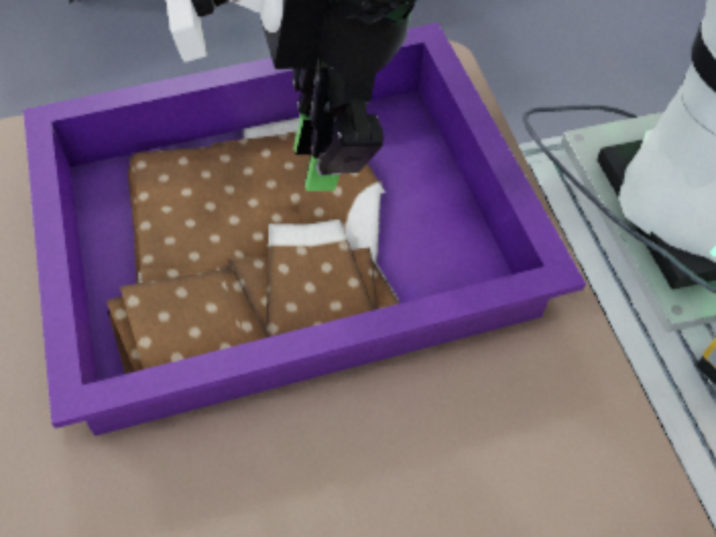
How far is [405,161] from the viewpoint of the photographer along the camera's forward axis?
72.7 centimetres

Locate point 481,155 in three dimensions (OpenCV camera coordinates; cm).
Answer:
(9.9, -9.2, 66.2)

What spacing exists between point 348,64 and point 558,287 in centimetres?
22.4

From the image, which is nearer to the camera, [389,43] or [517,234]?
[389,43]

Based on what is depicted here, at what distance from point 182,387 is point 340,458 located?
0.410 feet

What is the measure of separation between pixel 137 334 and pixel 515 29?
5.908 ft

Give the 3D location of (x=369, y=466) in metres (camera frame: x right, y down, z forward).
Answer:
(0.008, 0.138, 0.576)

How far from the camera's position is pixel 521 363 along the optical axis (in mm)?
623

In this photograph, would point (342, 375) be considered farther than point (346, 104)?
Yes

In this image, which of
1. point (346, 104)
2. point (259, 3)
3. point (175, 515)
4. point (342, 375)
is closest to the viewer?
point (259, 3)

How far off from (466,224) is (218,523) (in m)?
0.31

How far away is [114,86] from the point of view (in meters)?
2.01

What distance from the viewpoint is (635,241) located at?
831 millimetres

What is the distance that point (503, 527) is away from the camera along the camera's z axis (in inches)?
21.84

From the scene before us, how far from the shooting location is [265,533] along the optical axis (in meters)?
0.55

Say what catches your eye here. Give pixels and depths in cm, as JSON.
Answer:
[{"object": "tub", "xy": [444, 247], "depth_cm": 67.5}]

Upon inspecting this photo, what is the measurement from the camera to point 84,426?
23.15 inches

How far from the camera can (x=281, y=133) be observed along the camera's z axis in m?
0.74
